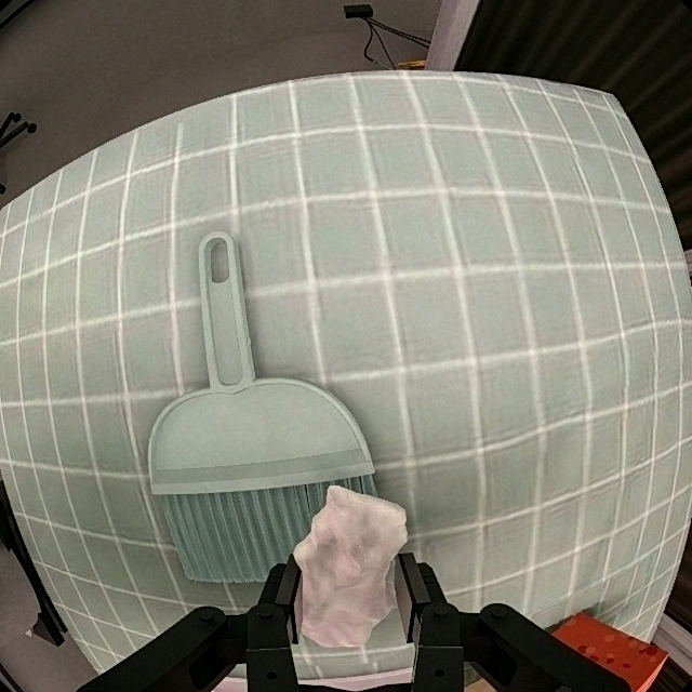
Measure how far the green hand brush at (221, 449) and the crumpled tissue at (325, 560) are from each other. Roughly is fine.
8 centimetres
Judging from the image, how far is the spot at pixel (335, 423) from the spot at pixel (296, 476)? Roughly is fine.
3 centimetres
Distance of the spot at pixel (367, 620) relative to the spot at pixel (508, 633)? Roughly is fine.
6 centimetres
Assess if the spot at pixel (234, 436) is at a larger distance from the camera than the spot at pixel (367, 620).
yep
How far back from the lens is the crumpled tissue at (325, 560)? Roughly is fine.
11 centimetres
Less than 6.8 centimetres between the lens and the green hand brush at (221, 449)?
nope
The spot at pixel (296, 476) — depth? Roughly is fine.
15 centimetres
